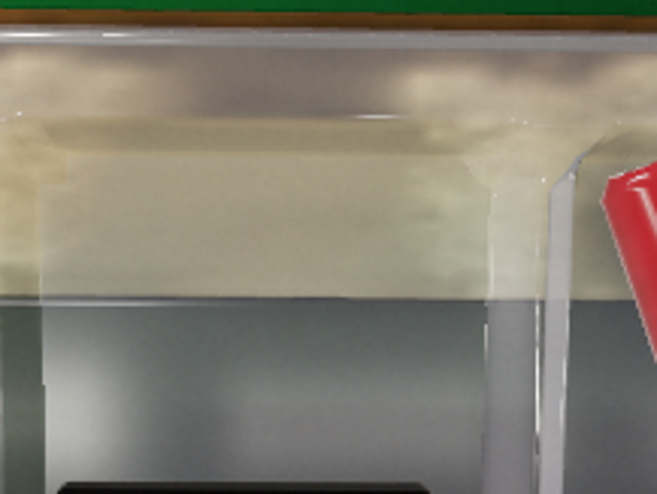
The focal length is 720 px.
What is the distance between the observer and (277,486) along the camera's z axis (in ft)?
0.311

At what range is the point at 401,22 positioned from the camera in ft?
0.422

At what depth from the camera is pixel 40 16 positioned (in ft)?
0.394

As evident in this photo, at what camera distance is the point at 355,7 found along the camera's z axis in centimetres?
13.5

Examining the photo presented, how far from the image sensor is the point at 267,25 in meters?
0.125

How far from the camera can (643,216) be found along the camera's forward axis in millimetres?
119

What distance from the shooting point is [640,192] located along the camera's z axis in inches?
4.69

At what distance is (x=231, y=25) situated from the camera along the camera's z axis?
0.125 metres
